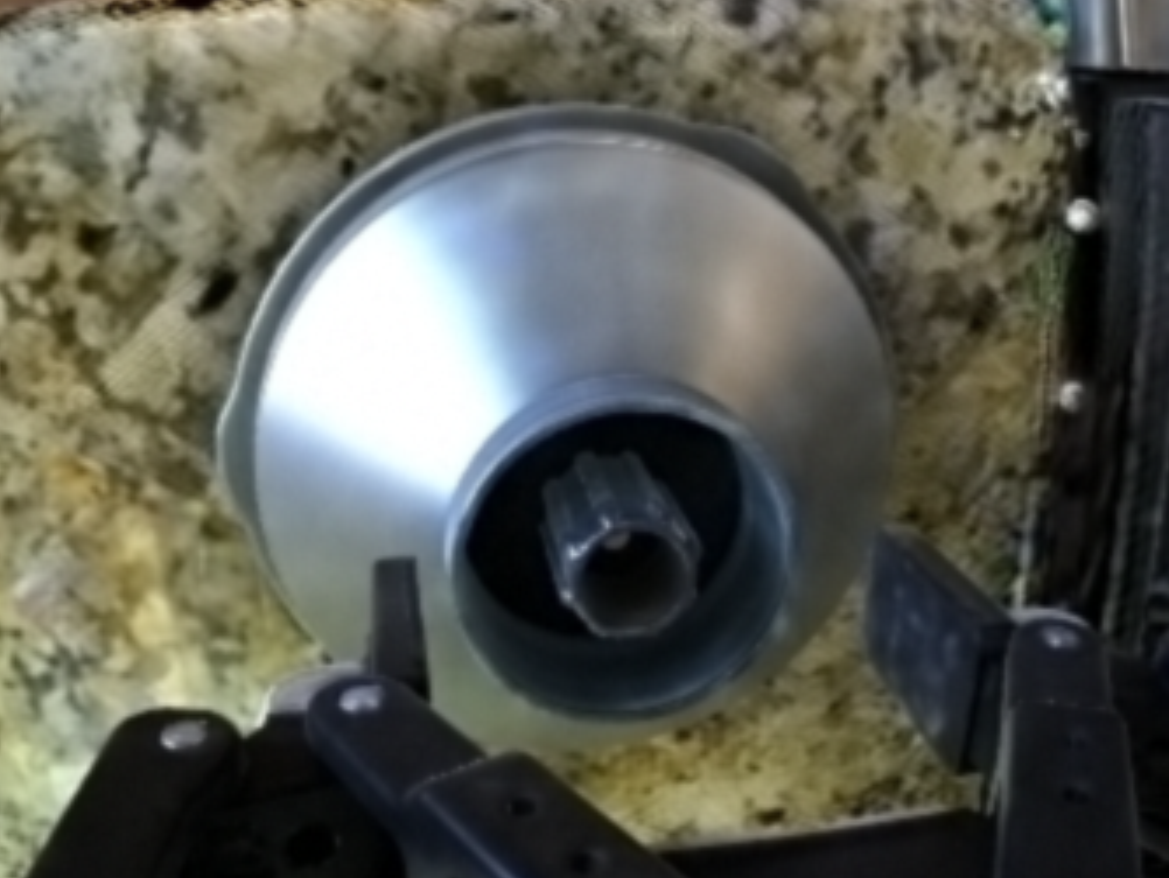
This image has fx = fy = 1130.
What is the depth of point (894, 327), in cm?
25.2
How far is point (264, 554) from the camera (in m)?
0.226
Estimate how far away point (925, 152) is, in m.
0.242
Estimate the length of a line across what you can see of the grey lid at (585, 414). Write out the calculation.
Real span ≈ 12.7 cm
Edges: (289, 612), (846, 241)
Apparent span = √((846 - 289)² + (612 - 241)²) = 669 px
